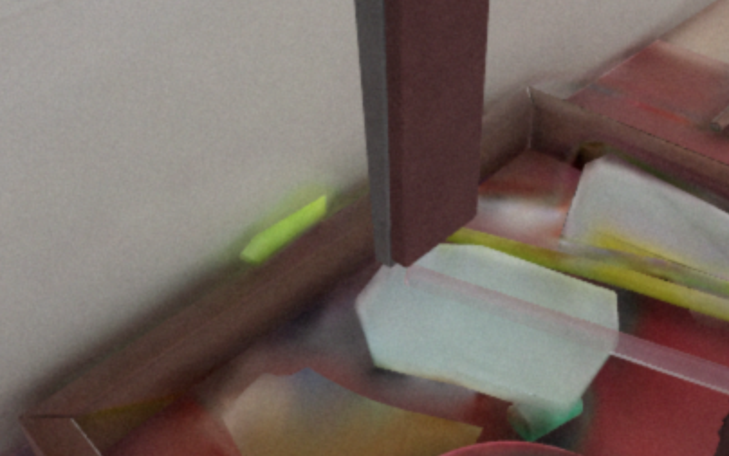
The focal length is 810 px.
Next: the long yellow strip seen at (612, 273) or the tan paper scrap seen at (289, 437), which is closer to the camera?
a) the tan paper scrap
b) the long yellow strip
a)
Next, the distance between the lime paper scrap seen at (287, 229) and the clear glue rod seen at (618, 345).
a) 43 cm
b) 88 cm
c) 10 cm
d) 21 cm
c)
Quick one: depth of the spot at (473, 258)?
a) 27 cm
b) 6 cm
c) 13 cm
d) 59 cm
a)
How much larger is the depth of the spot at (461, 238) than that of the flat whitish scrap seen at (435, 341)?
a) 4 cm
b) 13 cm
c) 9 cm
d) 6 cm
a)
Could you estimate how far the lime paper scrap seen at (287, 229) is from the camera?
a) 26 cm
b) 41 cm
a)
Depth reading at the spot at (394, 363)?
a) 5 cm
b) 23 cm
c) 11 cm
b)
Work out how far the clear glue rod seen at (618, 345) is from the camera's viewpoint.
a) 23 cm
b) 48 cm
a)
